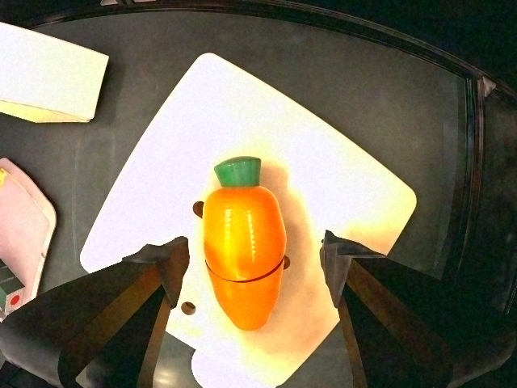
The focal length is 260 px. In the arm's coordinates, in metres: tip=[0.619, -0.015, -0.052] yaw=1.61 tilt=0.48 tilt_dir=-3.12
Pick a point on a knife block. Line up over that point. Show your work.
Knife block: at (38, 72)
Where the gripper would land: (255, 235)
Offset right in the picture ≈ -0.195 m
Offset up in the picture ≈ 0.127 m
Picture right, in the arm's axes = (cos(yaw), sin(yaw)) = (cos(1.61), sin(1.61)) = (-0.039, 0.999)
Picture up, in the arm's axes = (-sin(yaw), cos(yaw)) = (-0.999, -0.039)
Move = offset right * picture right + offset up * picture up = -0.195 * (-0.039, 0.999) + 0.127 * (-0.999, -0.039) = (-0.119, -0.200) m
New position = tip + move = (0.619, -0.015) + (-0.119, -0.200) = (0.500, -0.215) m
Distance to move = sqrt((-0.119)^2 + (-0.200)^2) = 0.233 m
Already lined up (within 0.02 m)? 0.233 >= 0.02, so no
